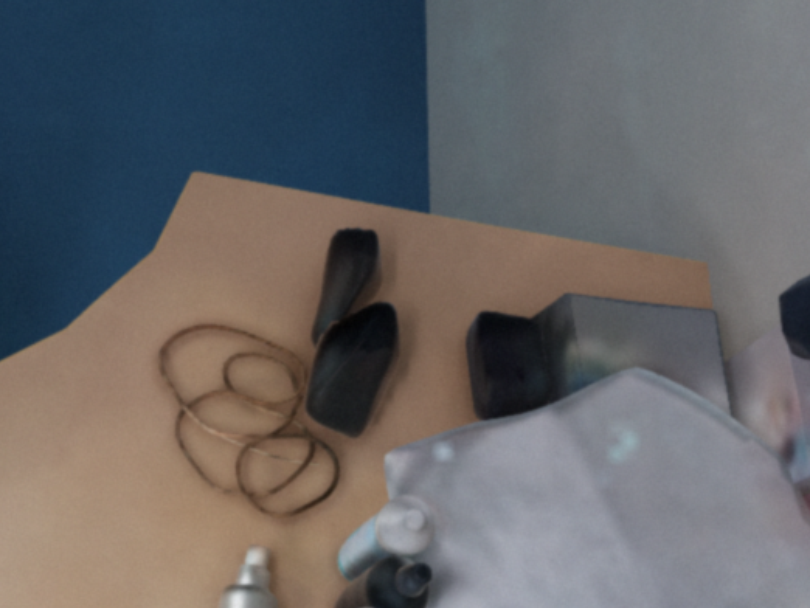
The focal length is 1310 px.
I need the length of the black case at <342, 369>. Report lengths in cm. Tell me briefly.
Measured along its longest side, the black case at <342, 369> is about 10.4 cm.

Not the length, the width: how wide is the black case at <342, 369>? Report lengths in cm. Tell me briefly.
A gripper closing on the black case at <342, 369> needs an opening of about 6.5 cm.

